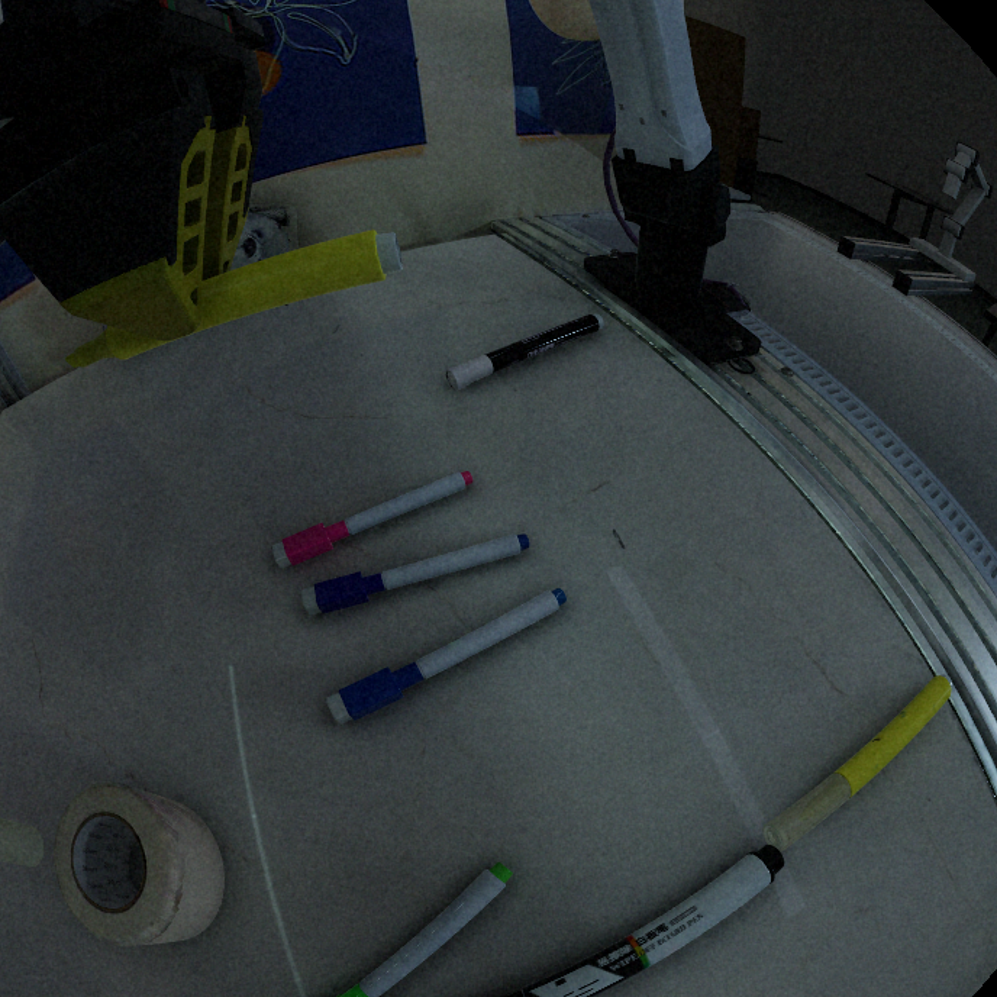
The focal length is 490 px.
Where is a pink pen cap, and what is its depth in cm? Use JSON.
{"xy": [305, 544], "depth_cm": 24.6}
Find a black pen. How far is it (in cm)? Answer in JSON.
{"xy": [535, 348], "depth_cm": 34.1}
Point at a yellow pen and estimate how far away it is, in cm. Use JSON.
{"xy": [228, 297], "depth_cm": 12.1}
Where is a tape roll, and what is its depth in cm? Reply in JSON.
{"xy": [94, 858], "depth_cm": 13.4}
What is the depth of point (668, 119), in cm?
22.0
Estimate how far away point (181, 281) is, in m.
0.101
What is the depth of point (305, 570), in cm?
25.0
